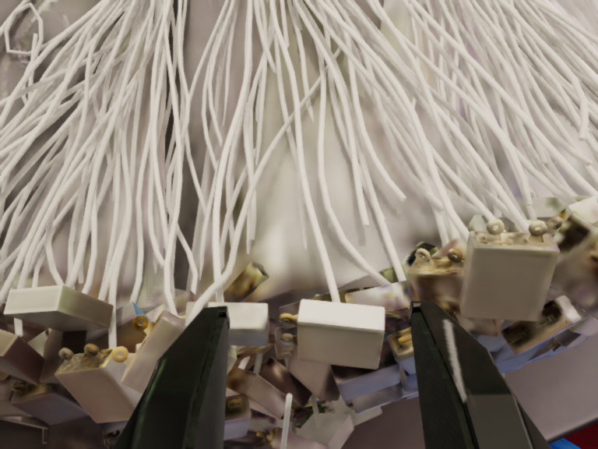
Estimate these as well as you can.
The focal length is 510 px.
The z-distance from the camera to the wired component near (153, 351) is 17.3 cm.
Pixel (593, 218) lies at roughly 20.3 cm from the camera.
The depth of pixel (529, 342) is 18.8 cm.
